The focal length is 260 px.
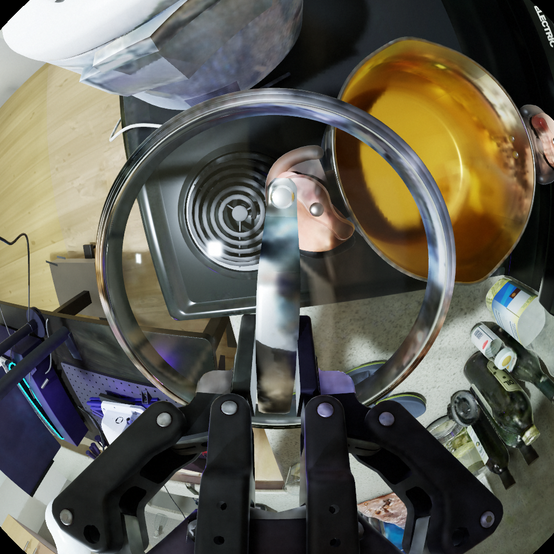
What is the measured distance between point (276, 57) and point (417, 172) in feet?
0.749

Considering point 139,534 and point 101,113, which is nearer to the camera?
point 139,534

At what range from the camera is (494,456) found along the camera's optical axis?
0.347 meters

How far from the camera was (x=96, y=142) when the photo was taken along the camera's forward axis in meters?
1.109

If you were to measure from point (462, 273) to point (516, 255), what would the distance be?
0.238 m

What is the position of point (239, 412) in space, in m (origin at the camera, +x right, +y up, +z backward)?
(-0.011, -0.039, -0.067)

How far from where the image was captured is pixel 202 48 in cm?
12.7

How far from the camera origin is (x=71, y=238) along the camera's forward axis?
1316 millimetres

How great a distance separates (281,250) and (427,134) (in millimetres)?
323

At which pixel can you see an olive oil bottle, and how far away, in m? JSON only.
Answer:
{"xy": [487, 376], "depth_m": 0.378}

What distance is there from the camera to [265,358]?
0.096 meters

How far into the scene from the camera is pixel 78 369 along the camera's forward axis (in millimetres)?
530

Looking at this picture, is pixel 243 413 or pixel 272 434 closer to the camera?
pixel 243 413

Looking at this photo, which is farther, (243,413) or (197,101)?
(197,101)

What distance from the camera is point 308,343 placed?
0.301 ft

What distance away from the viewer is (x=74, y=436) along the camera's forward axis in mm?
563

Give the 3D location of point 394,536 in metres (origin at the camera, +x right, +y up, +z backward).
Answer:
(0.471, -1.048, -0.578)

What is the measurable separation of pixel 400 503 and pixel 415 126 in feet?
3.906
